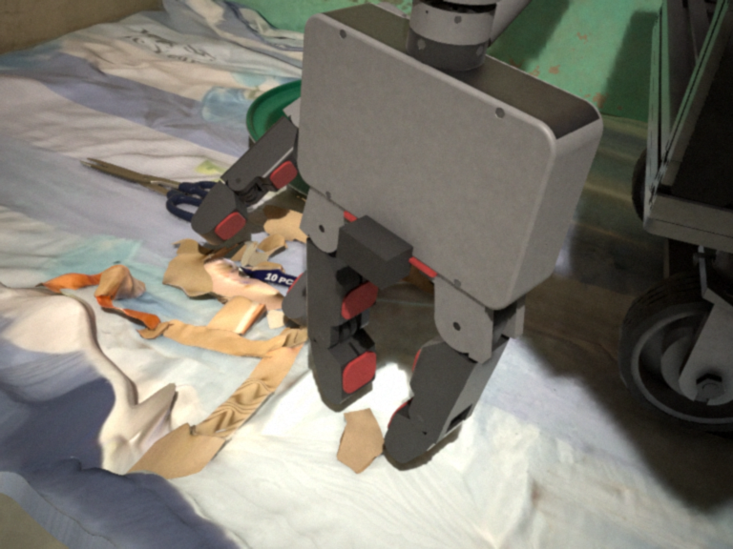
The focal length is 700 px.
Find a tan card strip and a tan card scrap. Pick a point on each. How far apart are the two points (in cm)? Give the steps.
Tan card strip: at (178, 333), depth ≈ 65.8 cm
Tan card scrap: at (230, 315), depth ≈ 66.8 cm
Difference in the image plane ≈ 5.0 cm
Depth difference = 66.8 - 65.8 = 1.0 cm
Total distance = sqrt(difference in the image plane^2 + depth difference^2) = sqrt(5.0^2 + 1.0^2) = 5.1 cm
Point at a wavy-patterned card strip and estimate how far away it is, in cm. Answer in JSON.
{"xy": [198, 450], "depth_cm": 53.9}
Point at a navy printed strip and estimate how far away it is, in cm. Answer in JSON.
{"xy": [274, 274], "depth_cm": 73.4}
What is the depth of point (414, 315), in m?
0.70
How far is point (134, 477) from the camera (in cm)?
50.7
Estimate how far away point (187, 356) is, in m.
0.63
